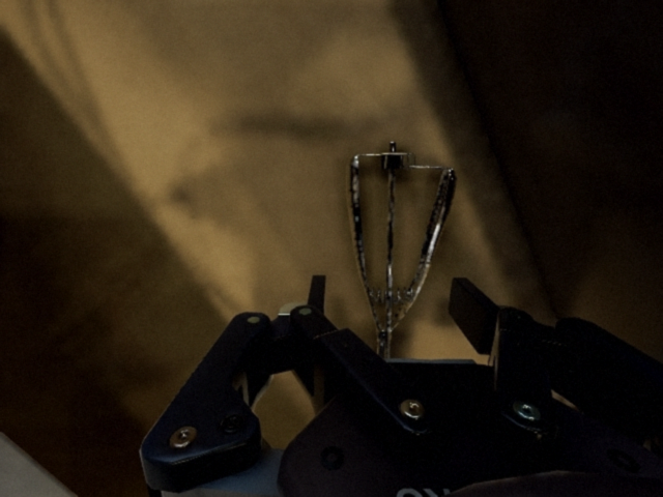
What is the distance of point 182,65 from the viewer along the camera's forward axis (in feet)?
0.559

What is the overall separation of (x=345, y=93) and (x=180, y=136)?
0.336 feet

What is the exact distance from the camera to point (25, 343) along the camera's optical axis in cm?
23.8

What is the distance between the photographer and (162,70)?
172 millimetres

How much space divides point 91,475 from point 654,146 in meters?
0.452

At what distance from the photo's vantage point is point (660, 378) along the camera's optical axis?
8.3cm

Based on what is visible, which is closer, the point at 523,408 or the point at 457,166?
the point at 523,408

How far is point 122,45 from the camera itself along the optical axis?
0.168m

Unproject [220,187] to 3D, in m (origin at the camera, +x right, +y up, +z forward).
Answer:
(-0.071, 0.039, 0.192)

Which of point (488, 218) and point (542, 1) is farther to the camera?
point (488, 218)

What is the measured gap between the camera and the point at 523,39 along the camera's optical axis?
0.113 metres

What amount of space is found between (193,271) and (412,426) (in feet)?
0.623

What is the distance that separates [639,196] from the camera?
99mm

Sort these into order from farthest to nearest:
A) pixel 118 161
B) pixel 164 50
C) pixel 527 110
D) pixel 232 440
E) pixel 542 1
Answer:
pixel 118 161 > pixel 164 50 > pixel 527 110 > pixel 542 1 > pixel 232 440

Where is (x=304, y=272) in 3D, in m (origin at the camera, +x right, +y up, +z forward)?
(-0.019, -0.017, 0.210)

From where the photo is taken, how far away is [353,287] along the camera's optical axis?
0.212 m

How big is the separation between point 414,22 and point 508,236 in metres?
0.138
